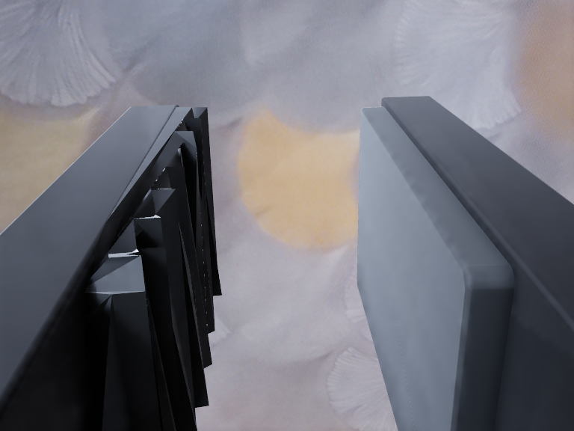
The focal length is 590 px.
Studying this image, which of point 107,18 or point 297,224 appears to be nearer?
point 107,18

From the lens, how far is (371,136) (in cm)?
7.1

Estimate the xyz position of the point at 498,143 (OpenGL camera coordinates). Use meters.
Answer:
(0.078, 0.027, -0.220)

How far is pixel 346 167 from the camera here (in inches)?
8.58

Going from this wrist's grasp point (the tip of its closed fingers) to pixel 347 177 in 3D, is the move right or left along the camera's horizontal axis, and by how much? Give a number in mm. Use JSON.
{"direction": "right", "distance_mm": 23}

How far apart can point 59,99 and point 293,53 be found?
77 mm

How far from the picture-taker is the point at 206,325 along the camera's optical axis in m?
0.07

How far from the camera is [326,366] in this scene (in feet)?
0.83

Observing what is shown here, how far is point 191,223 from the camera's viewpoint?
0.07m

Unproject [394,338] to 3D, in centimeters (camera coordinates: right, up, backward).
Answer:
(1.1, -1.3, -6.1)

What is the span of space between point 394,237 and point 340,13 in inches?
5.97

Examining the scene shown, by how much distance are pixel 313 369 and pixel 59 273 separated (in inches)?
8.97

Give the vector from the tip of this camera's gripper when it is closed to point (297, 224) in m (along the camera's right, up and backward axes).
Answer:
(0.004, -0.005, -0.140)

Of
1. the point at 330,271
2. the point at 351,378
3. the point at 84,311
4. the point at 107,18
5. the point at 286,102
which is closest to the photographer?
the point at 84,311

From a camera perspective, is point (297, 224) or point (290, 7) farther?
point (297, 224)

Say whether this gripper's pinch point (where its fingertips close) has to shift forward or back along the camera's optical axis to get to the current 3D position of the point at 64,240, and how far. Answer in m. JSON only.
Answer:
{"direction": "back", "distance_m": 0.043}

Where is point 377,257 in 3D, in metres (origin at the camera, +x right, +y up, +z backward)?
(0.011, -0.005, -0.070)

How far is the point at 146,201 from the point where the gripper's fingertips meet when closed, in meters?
0.04

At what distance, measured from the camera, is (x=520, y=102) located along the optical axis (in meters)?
0.21

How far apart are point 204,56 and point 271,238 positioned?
71 millimetres

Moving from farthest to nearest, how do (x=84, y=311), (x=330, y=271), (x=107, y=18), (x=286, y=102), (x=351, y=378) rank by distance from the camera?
(x=351, y=378) > (x=330, y=271) > (x=286, y=102) > (x=107, y=18) > (x=84, y=311)

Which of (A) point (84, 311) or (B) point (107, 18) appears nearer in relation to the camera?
(A) point (84, 311)

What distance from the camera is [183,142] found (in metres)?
0.06

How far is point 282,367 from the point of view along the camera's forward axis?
9.86 inches

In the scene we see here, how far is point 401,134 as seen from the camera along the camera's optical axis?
6.5 centimetres

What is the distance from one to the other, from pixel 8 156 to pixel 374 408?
0.596 feet

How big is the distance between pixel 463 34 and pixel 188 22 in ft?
0.30
